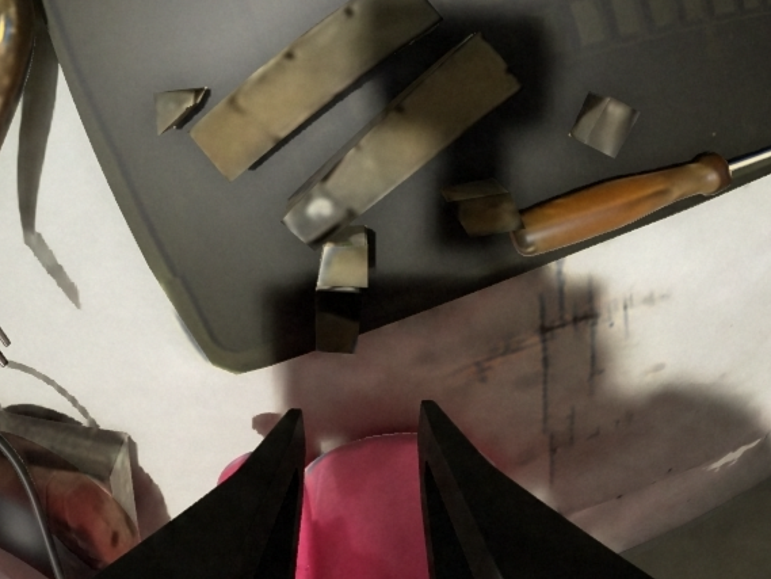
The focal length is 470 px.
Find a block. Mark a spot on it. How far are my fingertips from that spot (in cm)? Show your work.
Where the fingertips would meet: at (361, 422), depth: about 11.2 cm
Block: at (346, 316), depth: about 14.0 cm
Ahead = object depth - fingertip depth = 14.0 - 11.2 = 2.8 cm
Right of the fingertips: about -0.5 cm
Down from the fingertips: about -2.4 cm
Total distance = sqrt(ahead^2 + right^2 + down^2) = sqrt(2.8^2 + (-0.5)^2 + (-2.4)^2) = 3.7 cm
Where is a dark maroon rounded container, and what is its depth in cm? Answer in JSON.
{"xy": [38, 477], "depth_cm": 14.1}
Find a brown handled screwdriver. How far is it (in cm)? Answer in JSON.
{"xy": [573, 209], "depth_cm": 12.5}
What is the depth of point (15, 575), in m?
0.130
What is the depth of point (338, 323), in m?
0.141
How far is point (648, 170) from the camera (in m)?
0.132
